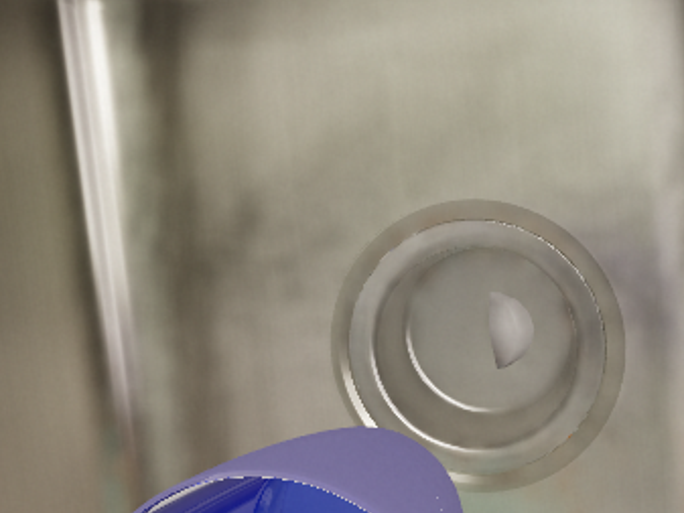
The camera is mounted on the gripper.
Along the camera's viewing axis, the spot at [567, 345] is 44.4 centimeters out.
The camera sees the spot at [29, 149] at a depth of 41.8 centimeters.
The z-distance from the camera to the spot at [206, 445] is 45.0 centimeters.
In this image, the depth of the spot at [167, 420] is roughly 45.3 centimeters.
